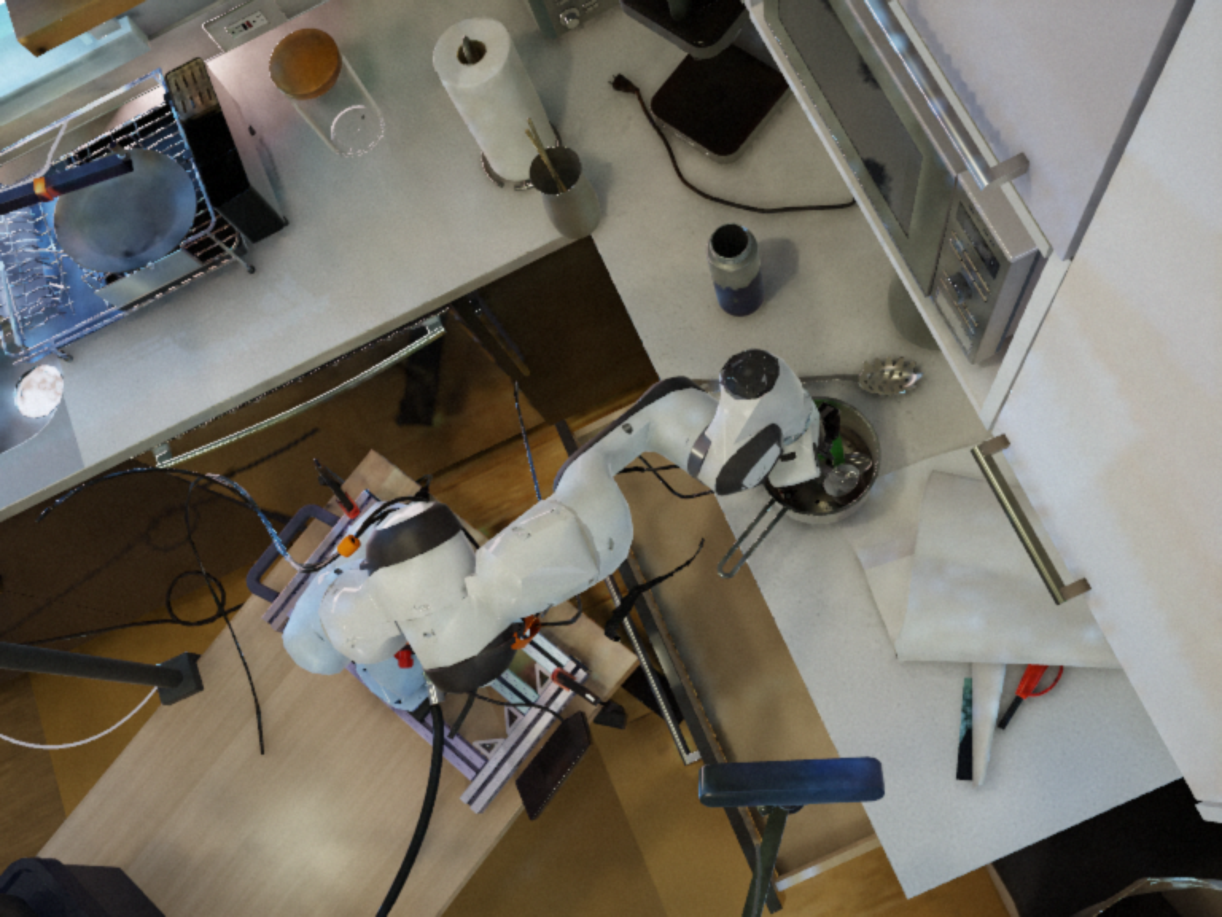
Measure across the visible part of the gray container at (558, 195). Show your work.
True span ≈ 8.0 cm
Edges: (542, 203), (589, 181)
Apparent span = √((589 - 542)² + (203 - 181)²) = 52 px
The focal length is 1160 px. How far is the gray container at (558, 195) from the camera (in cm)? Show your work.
Distance = focal length × true span / apparent span = 1160 × 8.0 / 52 = 178.5 cm
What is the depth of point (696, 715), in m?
1.704
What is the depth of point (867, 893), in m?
2.405
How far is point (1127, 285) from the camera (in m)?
0.716
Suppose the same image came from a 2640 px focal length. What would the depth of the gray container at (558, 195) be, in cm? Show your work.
Distance = focal length × true span / apparent span = 2640 × 8.0 / 52 = 406.2 cm
